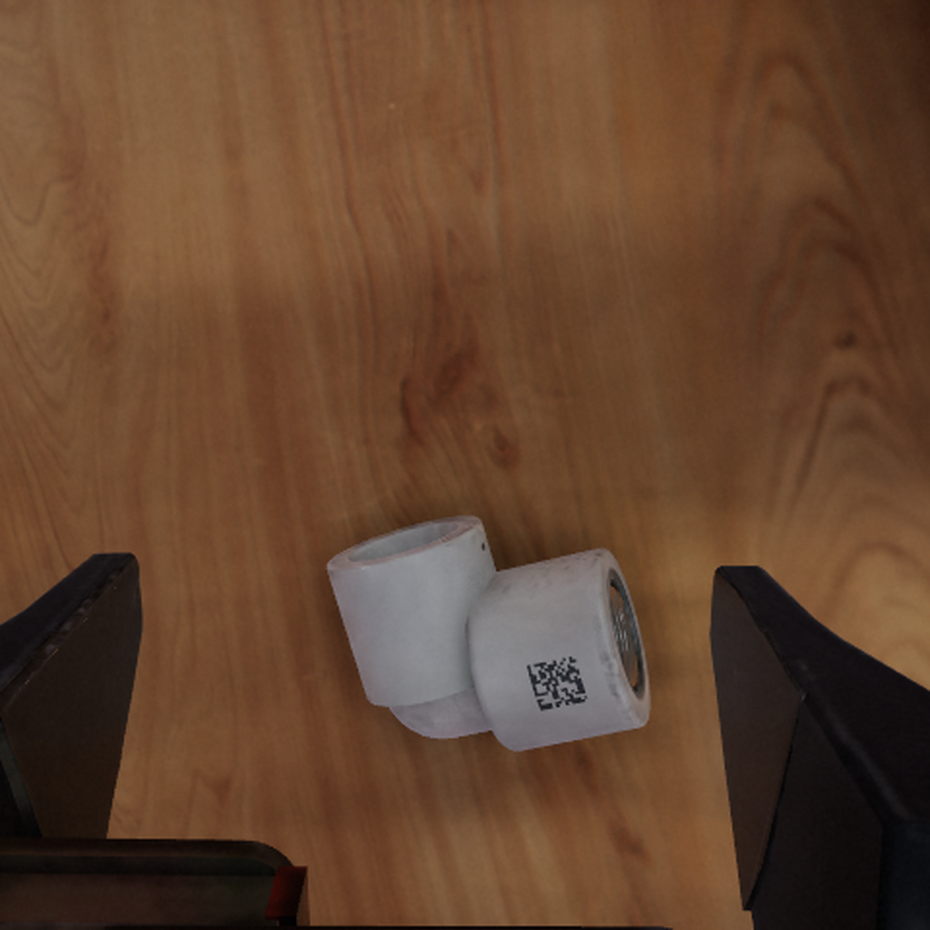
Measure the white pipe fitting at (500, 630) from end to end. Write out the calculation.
True span ≈ 6.1 cm
Opposite edges: (354, 660), (633, 604)
Span in the image = sqrt((633 - 354)^2 + (660 - 604)^2) = 285 px
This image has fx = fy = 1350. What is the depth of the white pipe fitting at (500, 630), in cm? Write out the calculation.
Distance = focal length * true span / span in the image = 1350 * 6.1 / 285 = 28.9 cm
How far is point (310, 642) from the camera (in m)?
0.315
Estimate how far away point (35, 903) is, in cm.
11.6
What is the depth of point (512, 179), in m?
0.280
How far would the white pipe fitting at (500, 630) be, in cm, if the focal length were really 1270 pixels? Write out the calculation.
Distance = focal length * true span / span in the image = 1270 * 6.1 / 285 = 27.2 cm
